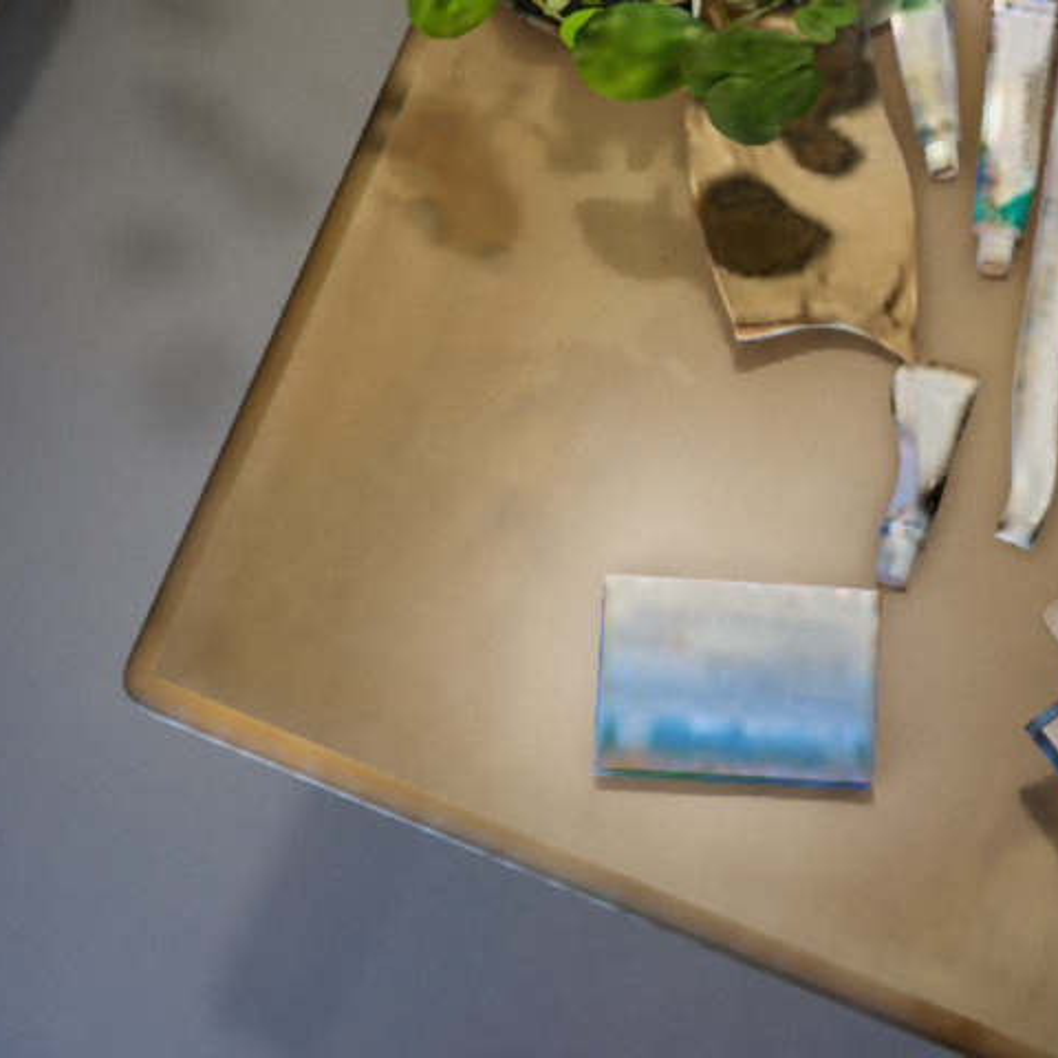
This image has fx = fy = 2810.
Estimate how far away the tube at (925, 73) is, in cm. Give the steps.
True span ≈ 2.2 cm
Opposite edges: (901, 76), (956, 70)
Apparent span = √((956 − 901)² + (76 − 70)²) = 55 px
Distance = focal length × true span / apparent span = 2810 × 2.2 / 55 = 112.4 cm
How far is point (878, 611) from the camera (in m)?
1.068
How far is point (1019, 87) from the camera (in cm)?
112.5
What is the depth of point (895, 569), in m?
1.081
